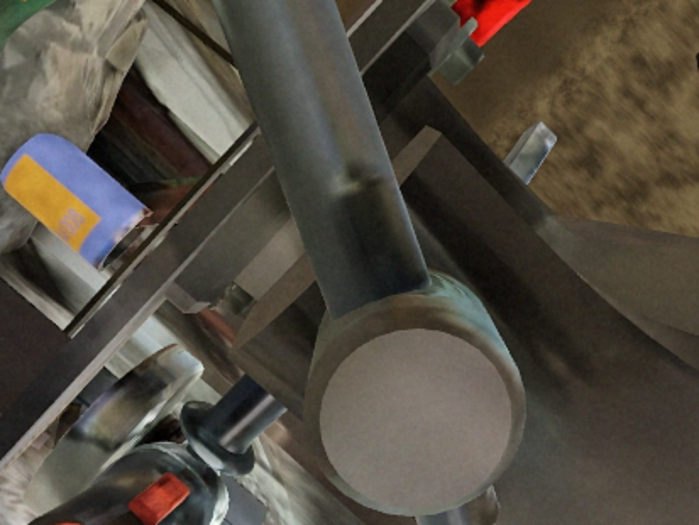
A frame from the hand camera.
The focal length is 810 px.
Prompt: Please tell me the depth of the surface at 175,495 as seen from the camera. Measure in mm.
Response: 413 millimetres.

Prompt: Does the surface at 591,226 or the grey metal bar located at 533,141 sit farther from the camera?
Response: The grey metal bar located at 533,141.

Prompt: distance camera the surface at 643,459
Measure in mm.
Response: 177 millimetres.

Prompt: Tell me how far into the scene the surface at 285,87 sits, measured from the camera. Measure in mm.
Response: 132 millimetres.

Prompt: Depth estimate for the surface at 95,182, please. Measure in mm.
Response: 749 millimetres.

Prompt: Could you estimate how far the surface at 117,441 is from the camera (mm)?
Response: 438 millimetres.

